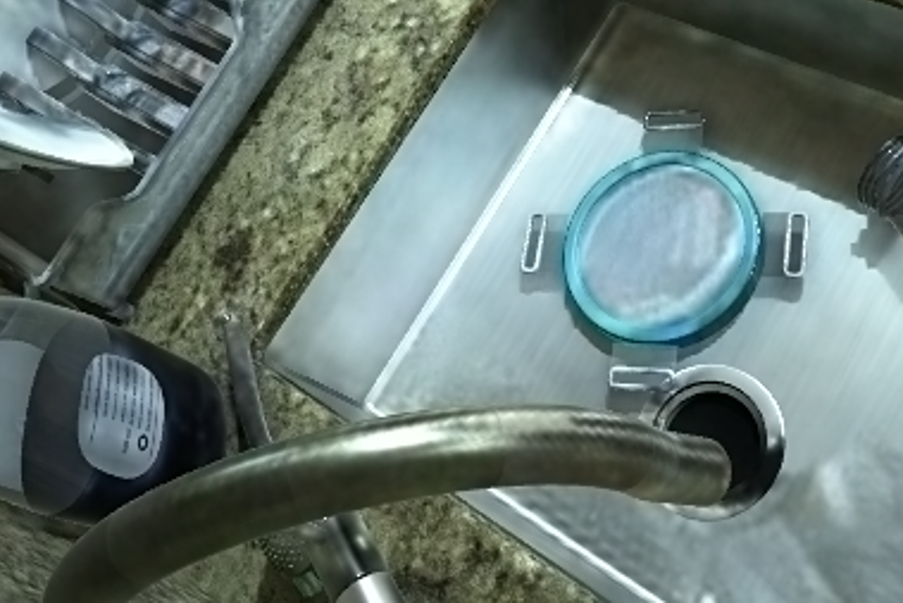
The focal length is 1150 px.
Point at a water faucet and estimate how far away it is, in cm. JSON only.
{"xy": [284, 494], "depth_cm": 29.4}
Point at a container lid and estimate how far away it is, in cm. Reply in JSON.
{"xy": [665, 258], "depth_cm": 83.1}
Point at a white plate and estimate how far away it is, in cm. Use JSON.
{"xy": [46, 134], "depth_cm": 80.2}
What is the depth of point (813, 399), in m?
0.763
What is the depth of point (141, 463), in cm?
65.1
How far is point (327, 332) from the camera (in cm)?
82.4
